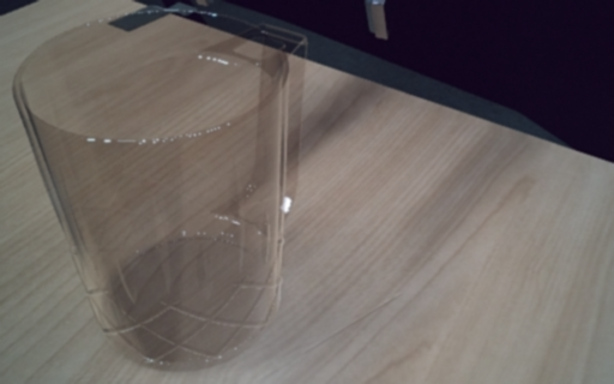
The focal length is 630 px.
Operator: distance camera the transparent mug at (146, 96)
Answer in a sentence.
Robot: The transparent mug at (146, 96) lies at roughly 226 mm from the camera.
Operator: If I'm looking through this camera, how far away is the spot at pixel (606, 135)? Answer in a sentence.
Robot: The scene depth at the spot at pixel (606, 135) is 1301 mm.
Operator: closest to cam between the spot at pixel (344, 342) and the spot at pixel (607, 67)? Answer in a sentence.
Robot: In the comparison between the spot at pixel (344, 342) and the spot at pixel (607, 67), the closer to the camera is the spot at pixel (344, 342).
Operator: From the camera's point of view, is the spot at pixel (552, 97) or the spot at pixel (525, 186) farther away? Answer in a sentence.
Robot: In this photo, of the spot at pixel (525, 186) and the spot at pixel (552, 97), the more distant one is the spot at pixel (552, 97).
Operator: Distance from camera to the spot at pixel (398, 114): does it exceed 230 mm? (Y/N)
Robot: Y
Operator: Tell me the distance from the camera to the spot at pixel (447, 235). Answer in a sentence.
Robot: Seen from the camera, the spot at pixel (447, 235) lies at a depth of 273 mm.
Operator: If I drew a straight line from the spot at pixel (447, 235) to the transparent mug at (146, 96), how long would it be? Answer in a sentence.
Robot: The estimated distance from the transparent mug at (146, 96) to the spot at pixel (447, 235) is 138 mm.
